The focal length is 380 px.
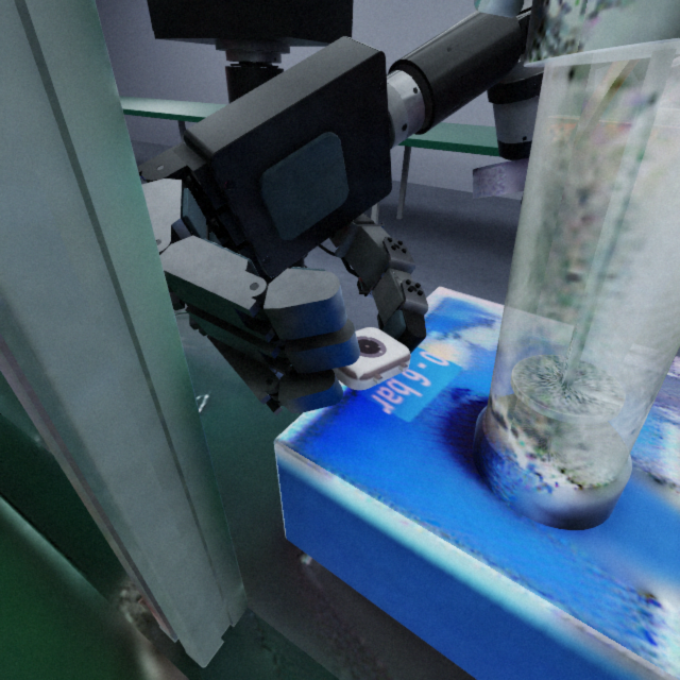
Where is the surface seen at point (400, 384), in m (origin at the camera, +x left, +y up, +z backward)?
(-0.043, -0.031, -0.270)

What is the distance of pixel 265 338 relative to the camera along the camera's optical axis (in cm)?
16.8

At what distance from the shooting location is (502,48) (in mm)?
266

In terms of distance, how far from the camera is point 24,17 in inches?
3.00

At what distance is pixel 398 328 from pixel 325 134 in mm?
126

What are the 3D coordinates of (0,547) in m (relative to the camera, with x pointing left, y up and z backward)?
(0.264, -0.162, -0.295)

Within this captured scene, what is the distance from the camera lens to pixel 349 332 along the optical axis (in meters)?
0.174

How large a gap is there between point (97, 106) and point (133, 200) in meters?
0.022

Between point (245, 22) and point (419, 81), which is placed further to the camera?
point (245, 22)

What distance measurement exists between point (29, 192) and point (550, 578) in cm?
22.8

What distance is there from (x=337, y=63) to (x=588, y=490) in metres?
0.257

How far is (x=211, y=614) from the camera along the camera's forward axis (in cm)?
22.9

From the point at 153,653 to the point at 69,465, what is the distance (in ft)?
0.608

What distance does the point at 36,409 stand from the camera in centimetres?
12.6

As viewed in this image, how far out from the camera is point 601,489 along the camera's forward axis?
0.567 ft

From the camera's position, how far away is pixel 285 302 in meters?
0.149

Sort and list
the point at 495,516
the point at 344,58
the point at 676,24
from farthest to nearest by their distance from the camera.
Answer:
the point at 344,58 → the point at 495,516 → the point at 676,24

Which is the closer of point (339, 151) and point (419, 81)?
point (339, 151)

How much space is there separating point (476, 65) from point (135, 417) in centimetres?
30.2

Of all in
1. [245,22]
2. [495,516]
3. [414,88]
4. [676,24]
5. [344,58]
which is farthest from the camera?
[245,22]

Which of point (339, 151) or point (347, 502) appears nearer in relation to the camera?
point (347, 502)

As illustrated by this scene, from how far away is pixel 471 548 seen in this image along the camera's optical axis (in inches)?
6.93

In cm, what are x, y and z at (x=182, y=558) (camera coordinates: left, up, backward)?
(7.4, -10.3, -17.8)
